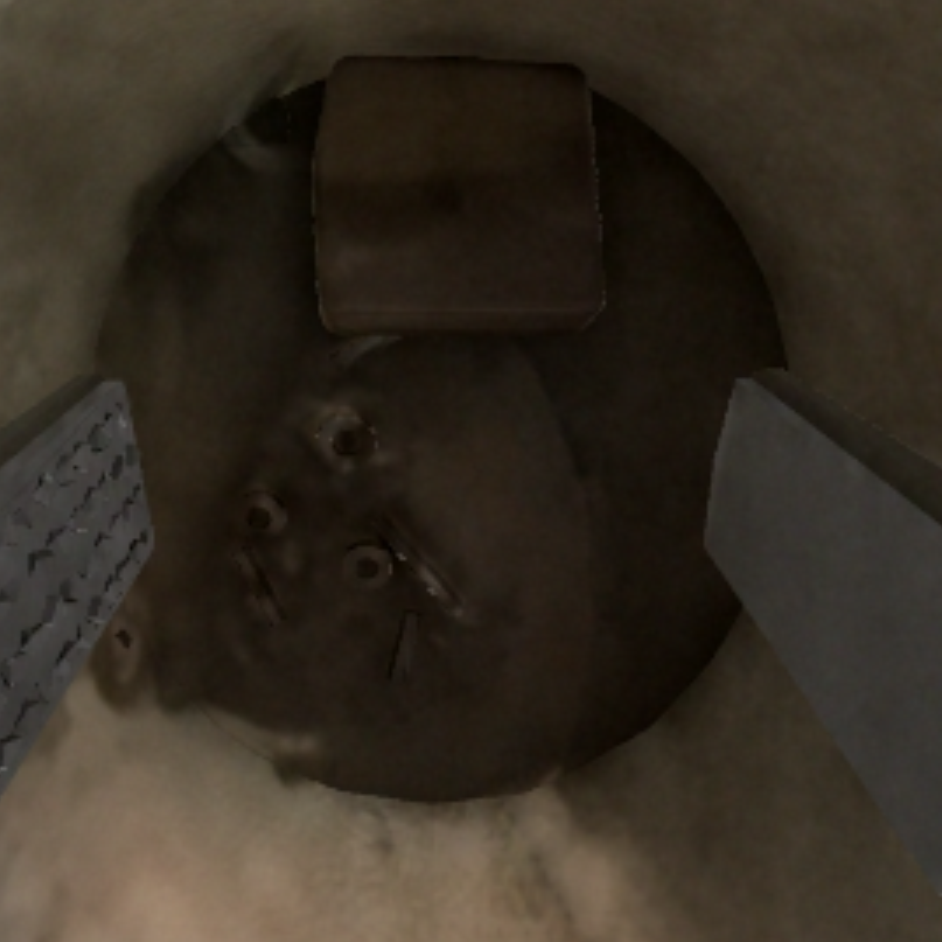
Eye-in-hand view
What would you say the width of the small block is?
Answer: 61 millimeters
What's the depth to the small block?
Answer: 150 millimeters
